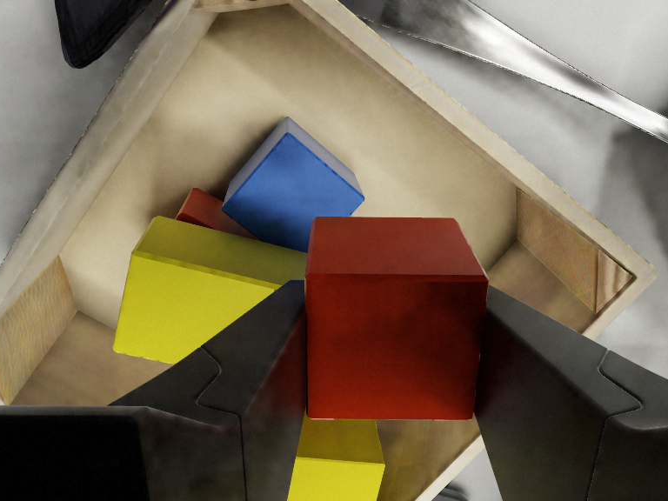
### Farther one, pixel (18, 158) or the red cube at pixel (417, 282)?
It's pixel (18, 158).

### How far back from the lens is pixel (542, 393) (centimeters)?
About 7.5 cm from the camera.

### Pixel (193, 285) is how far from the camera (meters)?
Approximately 0.141 m.

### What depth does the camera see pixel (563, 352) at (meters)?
It's about 0.076 m away.

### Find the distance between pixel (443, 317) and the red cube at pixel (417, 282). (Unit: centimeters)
About 0.7 cm.

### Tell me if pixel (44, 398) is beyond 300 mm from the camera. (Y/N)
N

